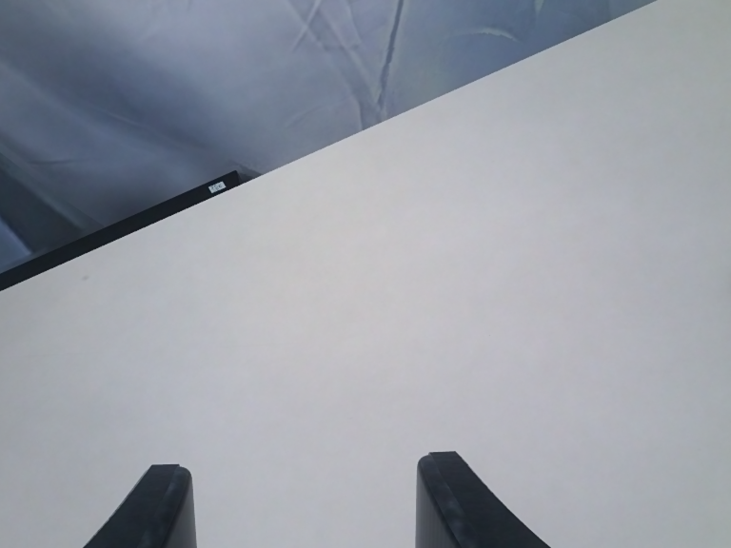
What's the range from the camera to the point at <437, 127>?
Close to 65.1 cm.
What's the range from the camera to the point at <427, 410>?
Close to 46.4 cm.
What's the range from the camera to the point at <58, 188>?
Close to 96.5 cm.
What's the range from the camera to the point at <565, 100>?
Close to 62.2 cm.
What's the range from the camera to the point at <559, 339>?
Close to 47.0 cm.
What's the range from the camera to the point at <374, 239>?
Close to 58.1 cm.
